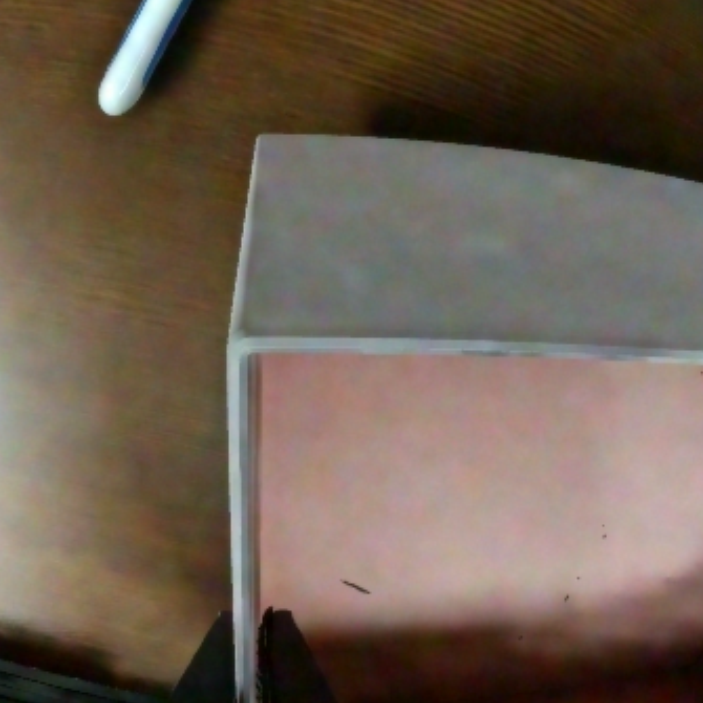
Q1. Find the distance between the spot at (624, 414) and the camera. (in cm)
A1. That's 15.4 centimeters.

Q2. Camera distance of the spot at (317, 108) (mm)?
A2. Around 138 millimeters.

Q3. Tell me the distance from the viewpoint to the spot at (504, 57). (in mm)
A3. It's 137 millimeters away.

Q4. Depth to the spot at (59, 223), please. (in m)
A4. Depth: 0.139 meters.

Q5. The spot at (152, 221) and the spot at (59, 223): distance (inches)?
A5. Approximately 0.9 inches.

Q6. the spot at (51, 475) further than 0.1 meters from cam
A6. yes

